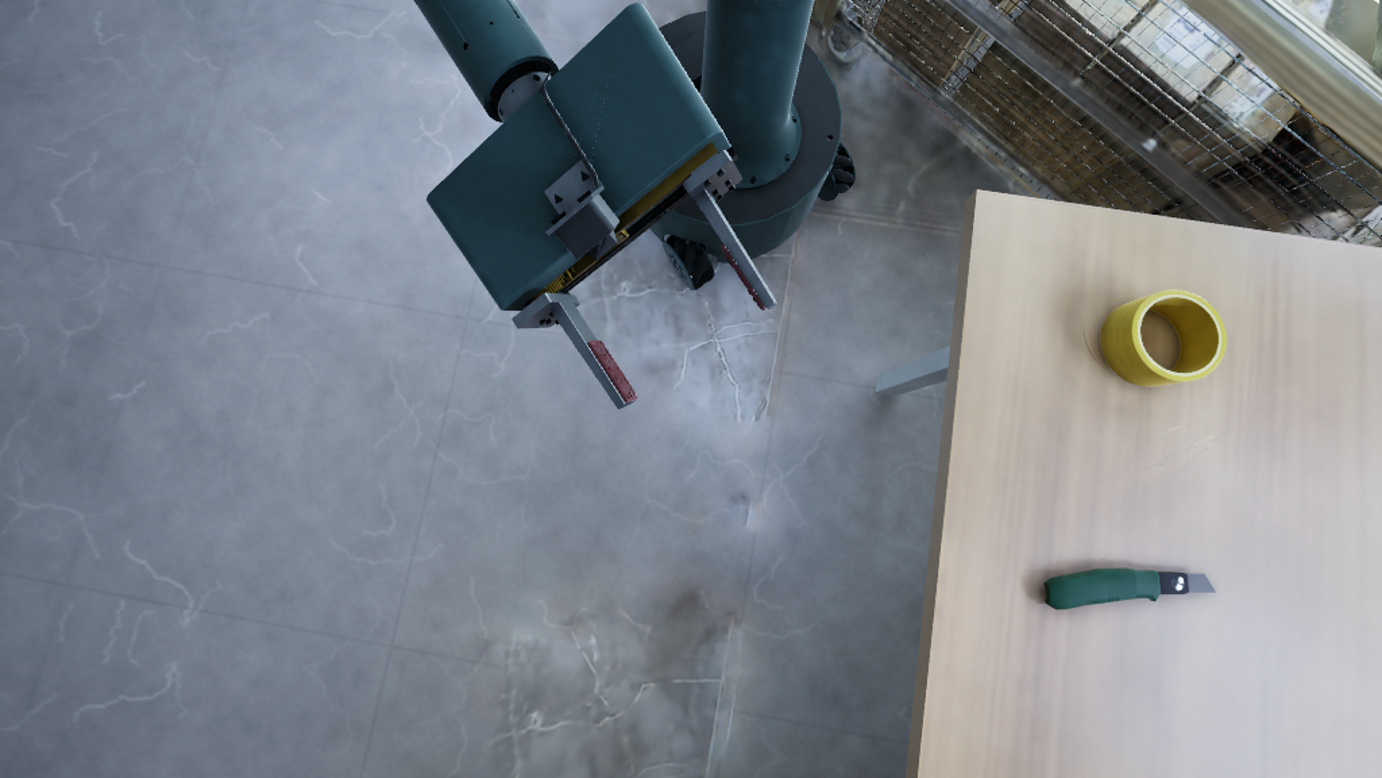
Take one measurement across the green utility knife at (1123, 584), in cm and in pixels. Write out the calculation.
Physical span ≈ 16.2 cm
Edge pixels: (1046, 592), (1206, 577)
Span in the image = √((1206 - 1046)² + (592 - 577)²) = 161 px
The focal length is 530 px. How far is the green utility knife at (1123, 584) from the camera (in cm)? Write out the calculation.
Depth = focal length · physical span / span in the image = 530 · 16.2 / 161 = 53.3 cm
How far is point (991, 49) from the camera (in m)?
1.073
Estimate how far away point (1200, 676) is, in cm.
51.3
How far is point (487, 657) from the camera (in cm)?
123.4
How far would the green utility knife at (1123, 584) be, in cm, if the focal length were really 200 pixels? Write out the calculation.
Depth = focal length · physical span / span in the image = 200 · 16.2 / 161 = 20.1 cm
